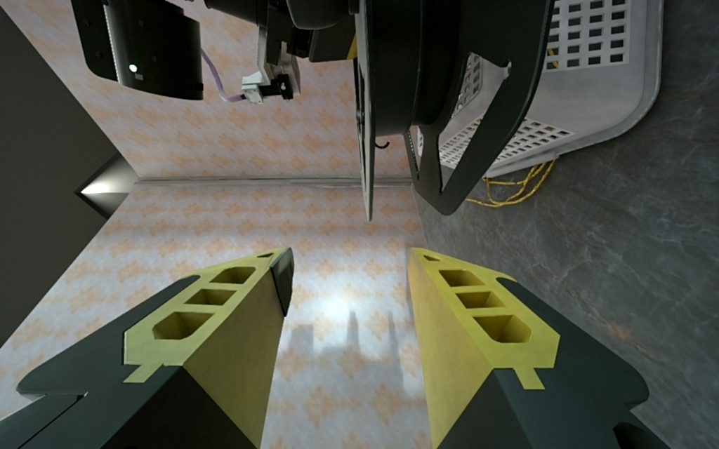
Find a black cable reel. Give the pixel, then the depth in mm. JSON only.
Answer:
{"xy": [418, 43], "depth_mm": 141}

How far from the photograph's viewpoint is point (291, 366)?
18.54 inches

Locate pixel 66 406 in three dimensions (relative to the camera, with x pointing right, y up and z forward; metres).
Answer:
(-0.043, -0.027, 0.034)

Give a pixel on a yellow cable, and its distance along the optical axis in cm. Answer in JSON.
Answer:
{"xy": [550, 165], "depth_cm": 25.5}

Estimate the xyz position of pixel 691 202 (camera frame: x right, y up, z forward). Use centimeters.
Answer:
(21.8, 1.4, 15.3)

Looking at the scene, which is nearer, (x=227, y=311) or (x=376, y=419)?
(x=227, y=311)

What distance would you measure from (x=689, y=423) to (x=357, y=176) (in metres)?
0.78

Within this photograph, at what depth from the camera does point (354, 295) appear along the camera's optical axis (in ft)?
1.87

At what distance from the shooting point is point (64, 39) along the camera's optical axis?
1.692 feet

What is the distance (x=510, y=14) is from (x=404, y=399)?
547 millimetres

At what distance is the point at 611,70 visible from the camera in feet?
0.58

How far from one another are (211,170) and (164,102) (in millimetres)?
229

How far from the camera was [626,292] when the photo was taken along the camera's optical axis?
0.19 meters

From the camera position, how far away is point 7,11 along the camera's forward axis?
0.48m

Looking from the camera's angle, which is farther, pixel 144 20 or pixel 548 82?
pixel 548 82

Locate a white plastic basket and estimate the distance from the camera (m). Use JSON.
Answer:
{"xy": [569, 99], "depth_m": 0.184}

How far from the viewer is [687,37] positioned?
0.506 feet

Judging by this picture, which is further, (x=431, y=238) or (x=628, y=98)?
(x=431, y=238)

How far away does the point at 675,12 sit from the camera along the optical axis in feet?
0.52

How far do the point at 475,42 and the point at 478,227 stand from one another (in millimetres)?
323
